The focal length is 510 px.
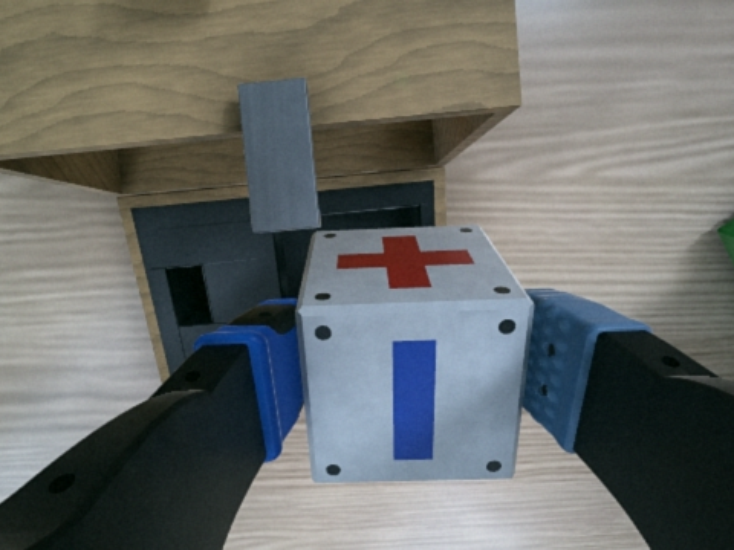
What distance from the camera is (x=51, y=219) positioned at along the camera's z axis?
7.85 inches

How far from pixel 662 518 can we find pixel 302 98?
9.1 cm

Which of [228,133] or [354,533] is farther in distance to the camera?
[354,533]

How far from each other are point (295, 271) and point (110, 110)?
115 millimetres

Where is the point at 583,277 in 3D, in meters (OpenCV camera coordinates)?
(0.092, 0.001, 0.223)

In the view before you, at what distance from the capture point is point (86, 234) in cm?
20.2

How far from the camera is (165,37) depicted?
0.095 metres

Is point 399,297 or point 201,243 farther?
point 201,243

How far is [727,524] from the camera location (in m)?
0.071

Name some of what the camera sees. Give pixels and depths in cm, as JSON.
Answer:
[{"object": "white cube", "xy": [404, 379], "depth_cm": 10.9}]

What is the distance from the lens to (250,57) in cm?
9.6

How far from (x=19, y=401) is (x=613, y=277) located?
0.269 m

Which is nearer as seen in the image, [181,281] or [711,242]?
[181,281]

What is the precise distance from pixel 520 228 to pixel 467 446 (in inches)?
4.70

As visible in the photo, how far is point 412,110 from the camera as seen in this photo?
98 mm

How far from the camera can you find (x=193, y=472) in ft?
0.251

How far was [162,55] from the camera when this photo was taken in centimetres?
9.5

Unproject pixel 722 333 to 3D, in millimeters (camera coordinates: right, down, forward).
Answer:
(158, 26, 237)
